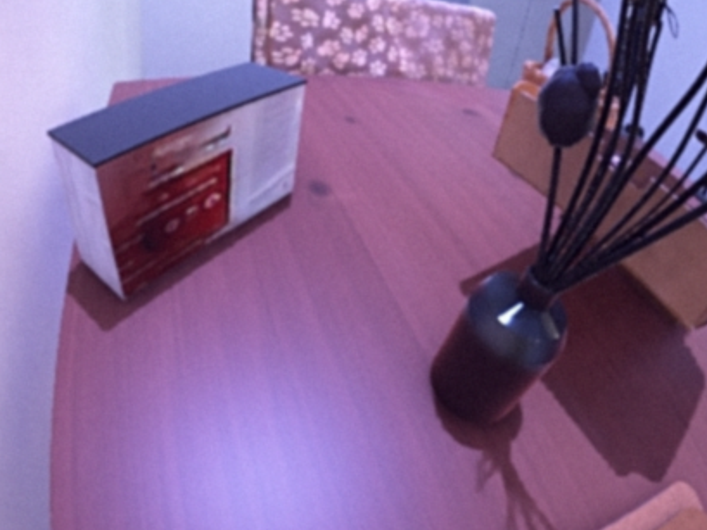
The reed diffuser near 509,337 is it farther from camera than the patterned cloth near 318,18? no
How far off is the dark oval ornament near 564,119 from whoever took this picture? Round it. 0.17m
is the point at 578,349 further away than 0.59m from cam no
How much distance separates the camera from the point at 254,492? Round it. 0.20m
